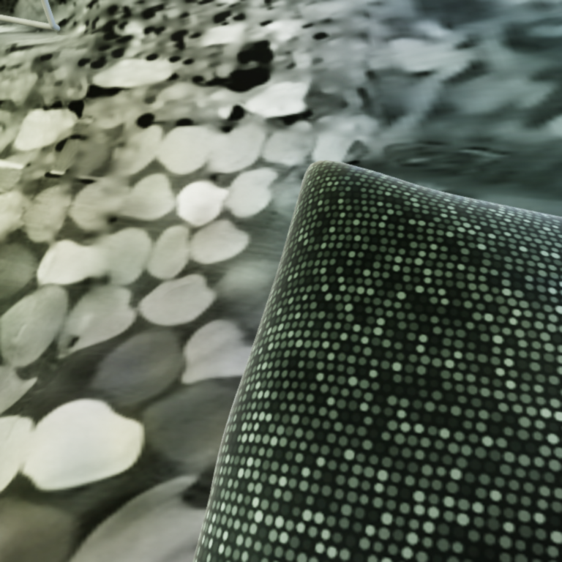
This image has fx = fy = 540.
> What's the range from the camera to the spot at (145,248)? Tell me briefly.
The range from the camera to the spot at (145,248) is 0.408 meters.
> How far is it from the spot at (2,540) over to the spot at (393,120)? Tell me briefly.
The distance separating the spot at (2,540) and the spot at (393,120) is roughly 0.407 meters.
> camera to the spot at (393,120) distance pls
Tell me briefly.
Looking through the camera, the spot at (393,120) is about 0.462 meters away.
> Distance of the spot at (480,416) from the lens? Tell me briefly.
The distance between the lens and the spot at (480,416) is 0.231 meters.
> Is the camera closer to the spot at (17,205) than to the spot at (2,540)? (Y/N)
N
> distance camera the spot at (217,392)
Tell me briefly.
The depth of the spot at (217,392) is 0.348 meters.
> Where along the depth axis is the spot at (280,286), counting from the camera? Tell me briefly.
From the lens, the spot at (280,286) is about 0.321 meters away.
